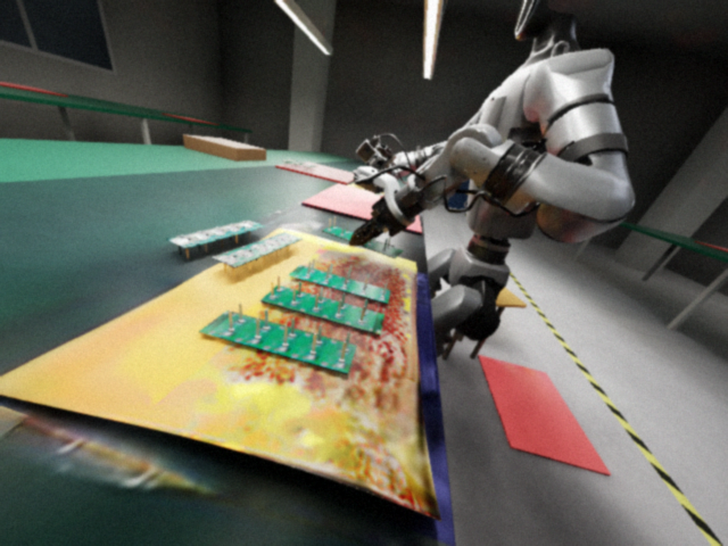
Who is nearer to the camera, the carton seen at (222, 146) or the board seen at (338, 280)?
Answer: the board
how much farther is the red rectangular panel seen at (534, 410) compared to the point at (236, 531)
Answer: 39.0 inches
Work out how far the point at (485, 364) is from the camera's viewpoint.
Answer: 52.3 inches
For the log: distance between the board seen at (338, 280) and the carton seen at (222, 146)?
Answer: 47.1 inches
